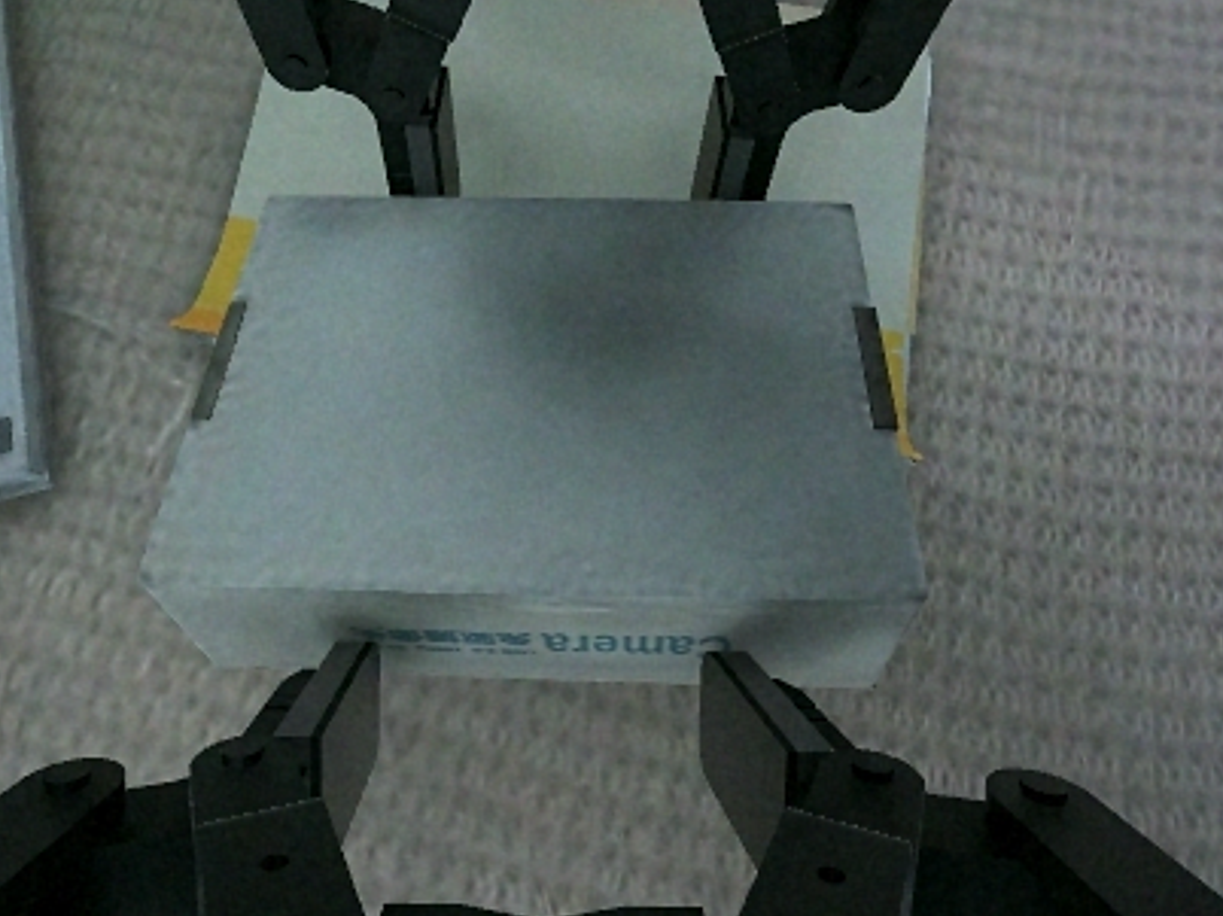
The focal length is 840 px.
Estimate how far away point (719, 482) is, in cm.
14.6
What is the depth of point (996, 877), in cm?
9.6
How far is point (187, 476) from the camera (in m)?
0.148
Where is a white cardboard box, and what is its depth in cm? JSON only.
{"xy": [470, 461], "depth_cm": 14.9}
